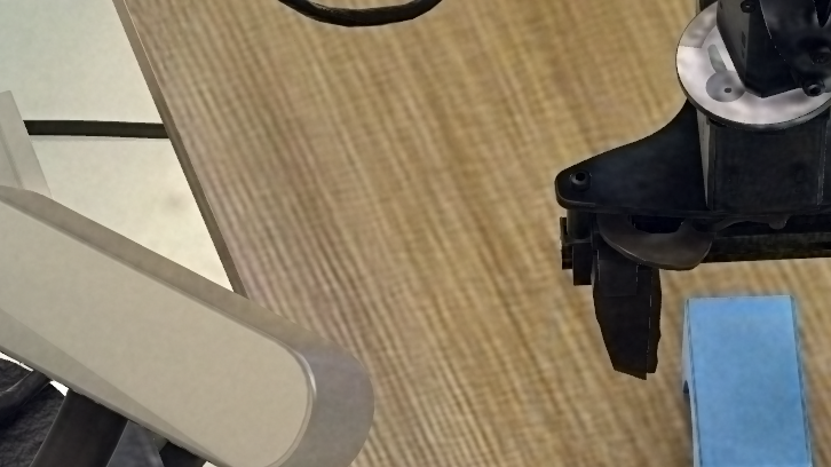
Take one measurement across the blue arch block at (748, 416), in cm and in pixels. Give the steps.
Physical size ≈ 3.0 cm
Endpoints: (692, 421), (806, 411)
Size in the image = sqrt((806 - 692)^2 + (421 - 411)^2) = 114 px
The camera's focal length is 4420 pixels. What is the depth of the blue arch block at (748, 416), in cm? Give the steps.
Depth = focal length * physical size / size in the image = 4420 * 3.0 / 114 = 116.3 cm
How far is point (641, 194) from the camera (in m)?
1.102
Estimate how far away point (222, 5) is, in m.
1.296
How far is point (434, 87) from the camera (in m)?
1.279
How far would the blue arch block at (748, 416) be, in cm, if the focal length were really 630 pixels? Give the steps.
Depth = focal length * physical size / size in the image = 630 * 3.0 / 114 = 16.6 cm
